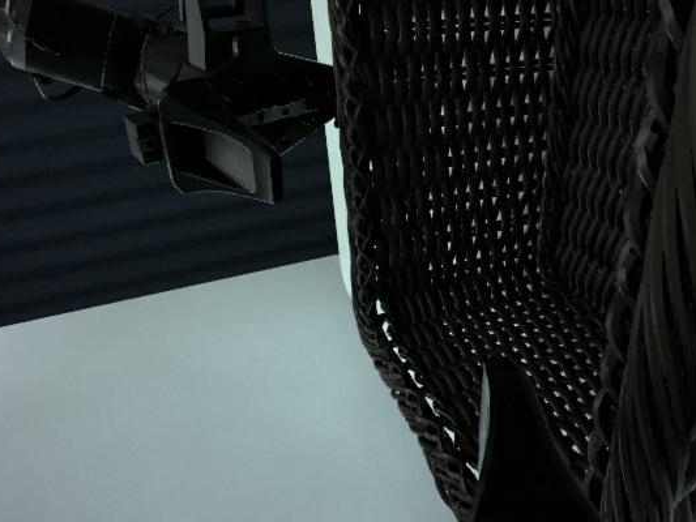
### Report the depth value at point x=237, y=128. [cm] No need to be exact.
Depth: 24 centimeters.

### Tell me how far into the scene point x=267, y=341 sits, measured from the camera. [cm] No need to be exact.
Roughly 74 centimeters.

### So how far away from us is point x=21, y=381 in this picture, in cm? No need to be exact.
It's about 71 centimeters away.

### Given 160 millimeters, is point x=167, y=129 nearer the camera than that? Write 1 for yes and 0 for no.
0

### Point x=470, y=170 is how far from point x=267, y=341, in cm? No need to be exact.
Roughly 52 centimeters in a straight line.

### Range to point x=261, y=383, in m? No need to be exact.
The camera is 0.65 meters from point x=261, y=383.

